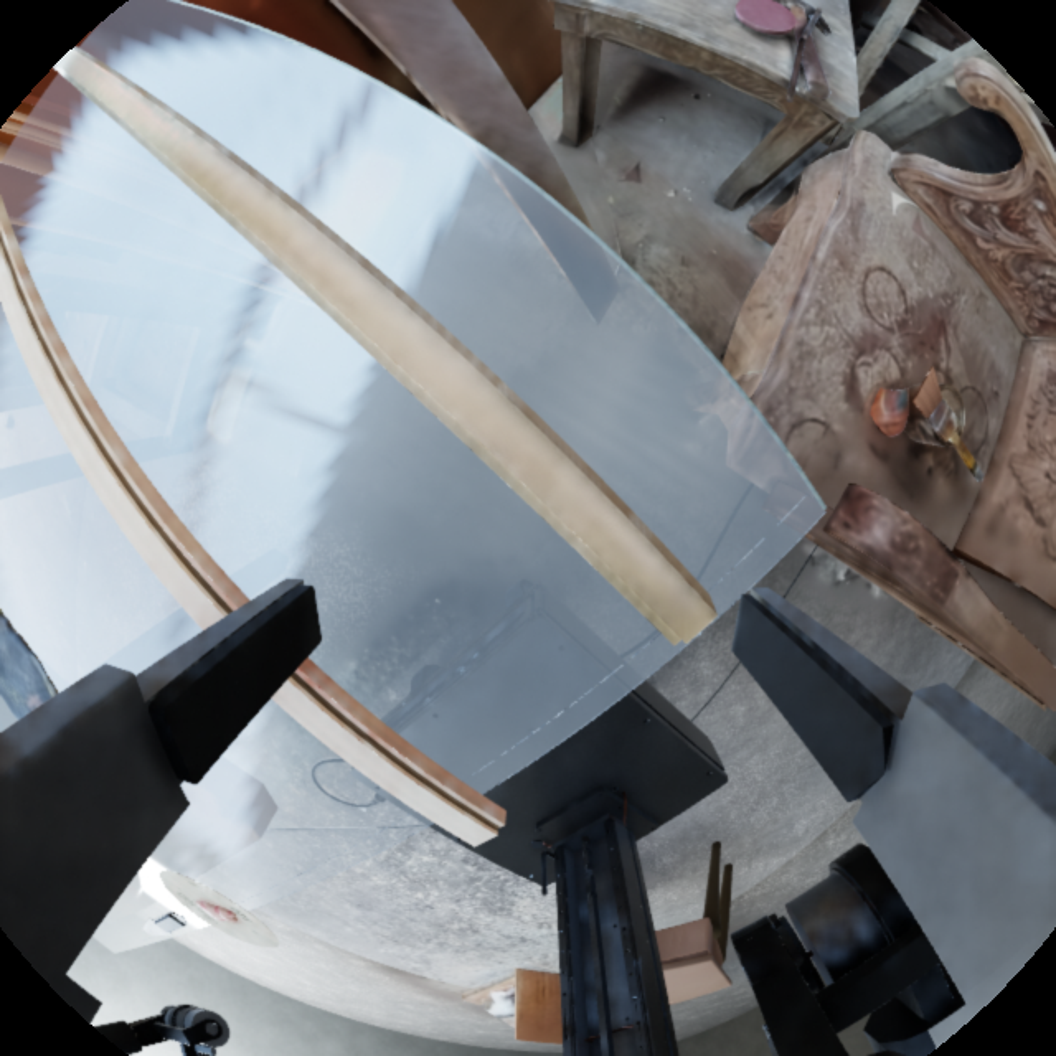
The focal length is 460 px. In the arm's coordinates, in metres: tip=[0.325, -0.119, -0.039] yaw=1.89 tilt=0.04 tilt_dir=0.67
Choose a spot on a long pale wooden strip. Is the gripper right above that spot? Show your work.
Long pale wooden strip: at (197, 583)
Going straight down, the gripper lands at: (526, 565)
Gap right in the image ≈ -0.094 m
Gap up in the image ≈ -0.006 m
Image right, in the arm's axes = (cos(yaw), sin(yaw)) = (cos(1.89), sin(1.89)) = (-0.314, 0.949)
Image up, in the arm's axes = (-sin(yaw), cos(yaw)) = (-0.949, -0.314)
Move = gap right × image right + gap up × image up = -0.094 × (-0.314, 0.949) + (-0.006) × (-0.949, -0.314) = (0.035, -0.087) m
New position = tip + move = (0.325, -0.119) + (0.035, -0.087) = (0.360, -0.206) m
Length of the move = √(0.035² + (-0.087)²) = 0.094 m
Lined up (within 0.02 m)? 0.094 ≥ 0.02, so no
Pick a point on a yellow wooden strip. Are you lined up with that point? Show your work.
Yellow wooden strip: at (622, 560)
Going straight down, the gripper lands at: (526, 565)
Gap right in the image ≈ 0.022 m
Gap up in the image ≈ 0.005 m
Image right, in the arm's axes = (cos(yaw), sin(yaw)) = (cos(1.89), sin(1.89)) = (-0.314, 0.949)
Image up, in the arm's axes = (-sin(yaw), cos(yaw)) = (-0.949, -0.314)
Move = gap right × image right + gap up × image up = 0.022 × (-0.314, 0.949) + 0.005 × (-0.949, -0.314) = (-0.012, 0.019) m
New position = tip + move = (0.325, -0.119) + (-0.012, 0.019) = (0.313, -0.100) m
Length of the move = √((-0.012)² + 0.019²) = 0.022 m
Lined up (within 0.02 m)? 0.022 ≥ 0.02, so no
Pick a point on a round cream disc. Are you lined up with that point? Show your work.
Round cream disc: at (249, 923)
Going straight down, the gripper lands at: (526, 565)
Gap right in the image ≈ -0.176 m
Gap up in the image ≈ -0.258 m
Image right, in the arm's axes = (cos(yaw), sin(yaw)) = (cos(1.89), sin(1.89)) = (-0.314, 0.949)
Image up, in the arm's axes = (-sin(yaw), cos(yaw)) = (-0.949, -0.314)
Move = gap right × image right + gap up × image up = -0.176 × (-0.314, 0.949) + (-0.258) × (-0.949, -0.314) = (0.300, -0.086) m
New position = tip + move = (0.325, -0.119) + (0.300, -0.086) = (0.625, -0.205) m
Length of the move = √(0.300² + (-0.086)²) = 0.312 m
Lined up (within 0.02 m)? 0.312 ≥ 0.02, so no
